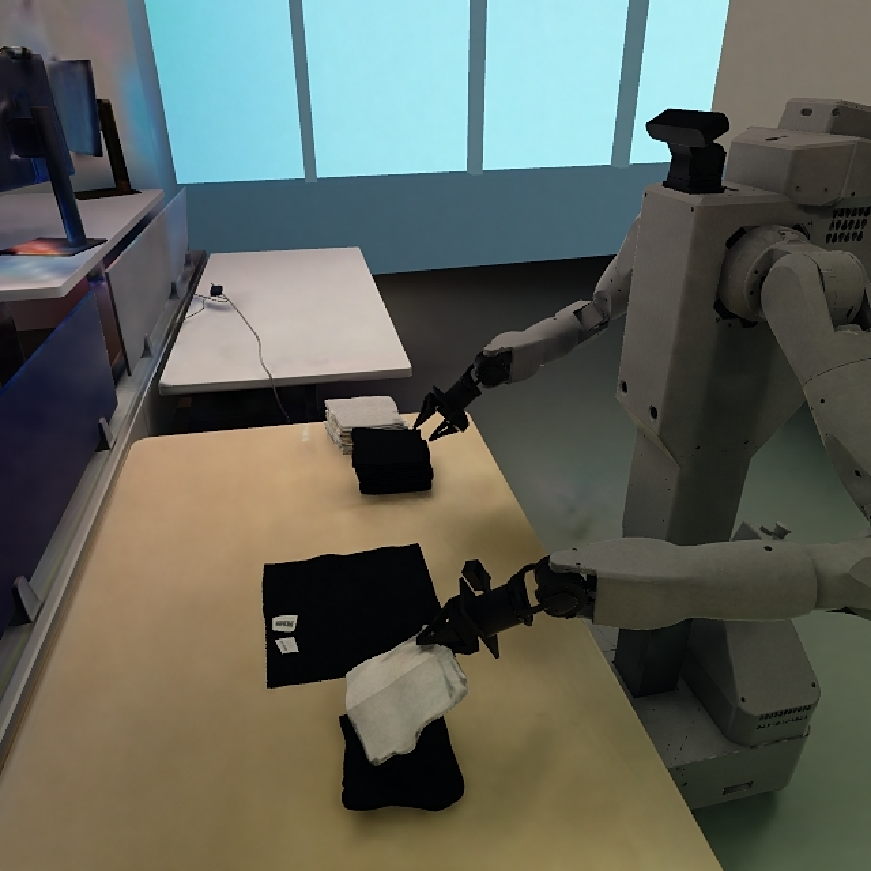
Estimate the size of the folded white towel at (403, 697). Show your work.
Real size ≈ 16.6 cm
Endpoints: (352, 725), (461, 667)
Size in pixels = √((461 - 352)² + (725 - 667)²) = 123 px
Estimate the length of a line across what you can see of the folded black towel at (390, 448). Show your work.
Real size ≈ 16.4 cm
Endpoints: (352, 448), (423, 448)
Size in pixels = 423 - 352 = 71 px
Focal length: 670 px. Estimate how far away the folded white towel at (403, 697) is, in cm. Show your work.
Distance = focal length × real size / size in pixels = 670 × 16.6 / 123 = 90.4 cm
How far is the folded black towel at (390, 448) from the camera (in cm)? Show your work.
Distance = focal length × real size / size in pixels = 670 × 16.4 / 71 = 154.8 cm
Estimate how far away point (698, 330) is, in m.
1.152
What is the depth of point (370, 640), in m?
1.149
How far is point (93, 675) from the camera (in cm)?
108.7
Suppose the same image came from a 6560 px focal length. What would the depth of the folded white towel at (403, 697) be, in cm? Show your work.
Distance = focal length × real size / size in pixels = 6560 × 16.6 / 123 = 885.3 cm
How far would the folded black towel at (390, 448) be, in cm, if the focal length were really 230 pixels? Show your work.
Distance = focal length × real size / size in pixels = 230 × 16.4 / 71 = 53.1 cm
